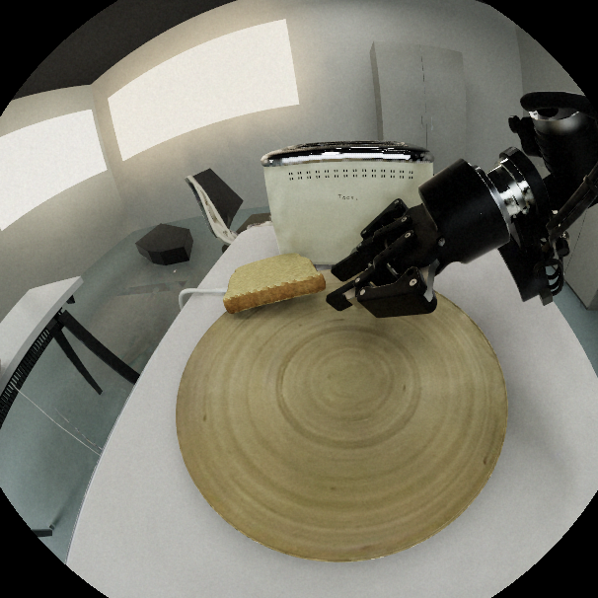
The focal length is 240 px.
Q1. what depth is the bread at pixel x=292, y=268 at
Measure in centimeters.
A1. 27.8cm

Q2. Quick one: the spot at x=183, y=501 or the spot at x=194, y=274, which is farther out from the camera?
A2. the spot at x=194, y=274

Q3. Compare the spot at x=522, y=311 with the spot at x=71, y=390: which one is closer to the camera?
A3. the spot at x=522, y=311

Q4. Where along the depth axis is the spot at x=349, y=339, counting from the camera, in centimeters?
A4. 24.3cm

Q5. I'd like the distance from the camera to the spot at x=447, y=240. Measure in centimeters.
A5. 14.1cm

